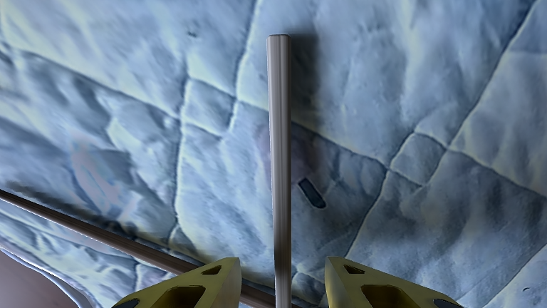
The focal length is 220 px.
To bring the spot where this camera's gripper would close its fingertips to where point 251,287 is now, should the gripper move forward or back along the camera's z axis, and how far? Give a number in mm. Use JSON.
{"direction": "forward", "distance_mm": 18}

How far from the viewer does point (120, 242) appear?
95 mm

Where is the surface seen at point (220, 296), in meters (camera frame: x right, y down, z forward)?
(-0.015, 0.040, 0.063)

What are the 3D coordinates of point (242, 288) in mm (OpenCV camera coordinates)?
(-14, 62, 103)

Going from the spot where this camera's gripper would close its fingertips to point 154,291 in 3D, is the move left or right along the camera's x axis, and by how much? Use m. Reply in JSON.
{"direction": "left", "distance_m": 0.037}

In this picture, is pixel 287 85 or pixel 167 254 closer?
pixel 287 85

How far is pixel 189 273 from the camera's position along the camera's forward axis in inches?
2.85

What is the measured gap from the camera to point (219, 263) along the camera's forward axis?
0.079 m

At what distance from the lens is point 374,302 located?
0.214 feet

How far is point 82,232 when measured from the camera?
3.63 inches

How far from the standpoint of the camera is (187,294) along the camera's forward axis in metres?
0.066

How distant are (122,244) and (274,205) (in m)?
0.068

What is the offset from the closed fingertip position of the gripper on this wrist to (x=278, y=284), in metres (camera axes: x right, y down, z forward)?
(-0.002, 0.008, 0.003)

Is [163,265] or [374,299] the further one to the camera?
[163,265]

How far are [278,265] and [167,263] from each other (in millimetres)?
49

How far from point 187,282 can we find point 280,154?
4.8 cm

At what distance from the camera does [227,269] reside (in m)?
0.074

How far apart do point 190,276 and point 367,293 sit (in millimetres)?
53

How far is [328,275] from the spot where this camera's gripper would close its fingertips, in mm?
18

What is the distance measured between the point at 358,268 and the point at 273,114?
57 millimetres

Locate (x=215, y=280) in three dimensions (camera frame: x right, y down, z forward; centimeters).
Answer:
(-1.7, 3.8, 6.8)

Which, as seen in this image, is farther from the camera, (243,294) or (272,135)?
(243,294)

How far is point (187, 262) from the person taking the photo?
0.101 metres

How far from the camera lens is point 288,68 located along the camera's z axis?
0.217 ft
